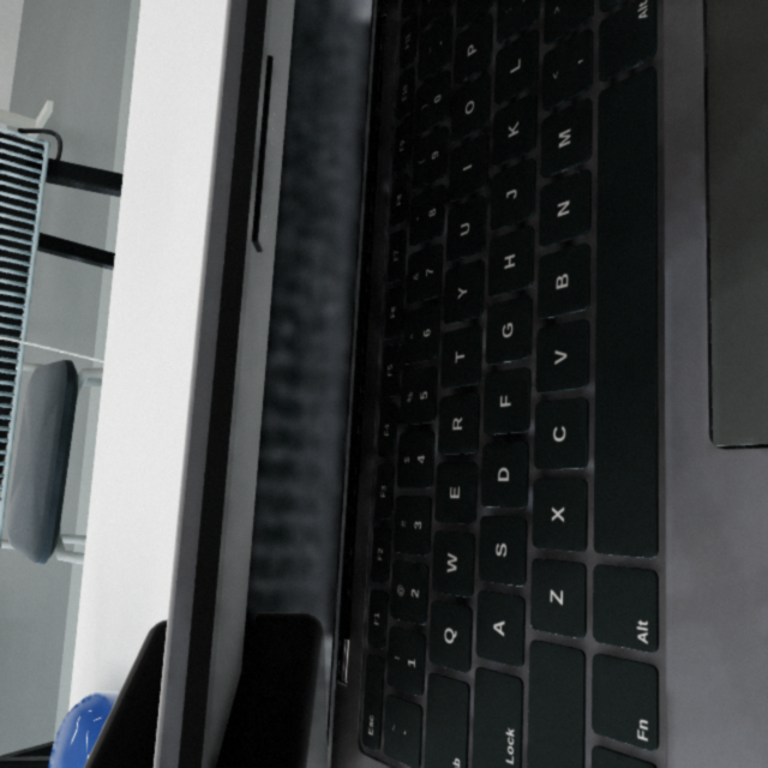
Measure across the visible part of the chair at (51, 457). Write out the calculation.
Real span ≈ 48.5 cm
Edge pixels: (41, 563), (62, 360)
Span in pixels = √((62 - 41)² + (563 - 360)²) = 204 px
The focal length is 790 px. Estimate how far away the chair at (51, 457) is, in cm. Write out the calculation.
Depth = focal length × real span / span in pixels = 790 × 48.5 / 204 = 187.8 cm
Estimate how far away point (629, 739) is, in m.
0.163
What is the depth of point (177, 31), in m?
0.522
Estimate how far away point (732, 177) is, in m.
0.162
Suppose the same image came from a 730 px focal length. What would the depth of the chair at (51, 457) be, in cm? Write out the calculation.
Depth = focal length × real span / span in pixels = 730 × 48.5 / 204 = 173.6 cm
